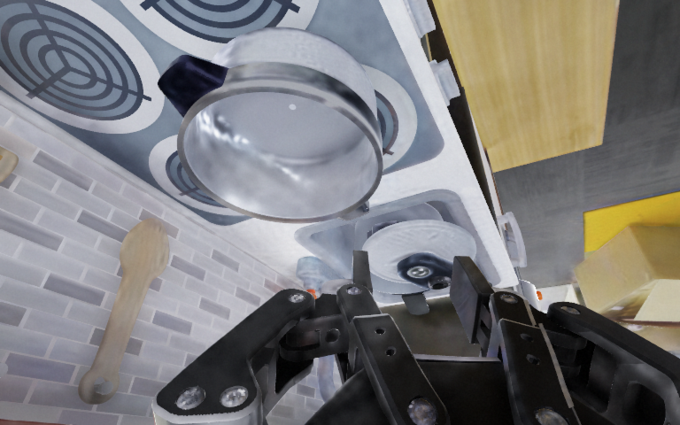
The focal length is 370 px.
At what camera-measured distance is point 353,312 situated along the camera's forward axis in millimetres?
111

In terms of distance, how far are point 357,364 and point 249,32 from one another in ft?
0.623

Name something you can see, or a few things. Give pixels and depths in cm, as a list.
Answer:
- grey pot (274, 139): 28.4 cm
- wooden spoon (146, 259): 32.5 cm

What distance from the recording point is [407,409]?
2.78 inches

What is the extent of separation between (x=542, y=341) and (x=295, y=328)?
70 mm

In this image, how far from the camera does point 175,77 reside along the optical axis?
0.179 m

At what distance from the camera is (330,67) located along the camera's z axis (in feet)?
0.651

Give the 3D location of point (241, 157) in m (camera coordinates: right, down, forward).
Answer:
(-0.076, -0.043, 0.282)

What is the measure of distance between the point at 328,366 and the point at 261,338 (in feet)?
1.192

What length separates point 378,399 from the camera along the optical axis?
79 mm

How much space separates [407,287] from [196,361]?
44.3 centimetres

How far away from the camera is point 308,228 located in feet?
1.295

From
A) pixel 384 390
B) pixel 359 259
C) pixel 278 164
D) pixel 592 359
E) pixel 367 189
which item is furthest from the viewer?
pixel 278 164

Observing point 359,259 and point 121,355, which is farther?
point 121,355

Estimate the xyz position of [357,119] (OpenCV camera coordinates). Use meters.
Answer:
(0.009, -0.048, 0.189)

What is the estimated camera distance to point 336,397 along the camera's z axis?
3.26 inches

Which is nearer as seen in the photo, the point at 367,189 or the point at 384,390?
the point at 384,390

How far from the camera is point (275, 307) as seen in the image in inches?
4.43
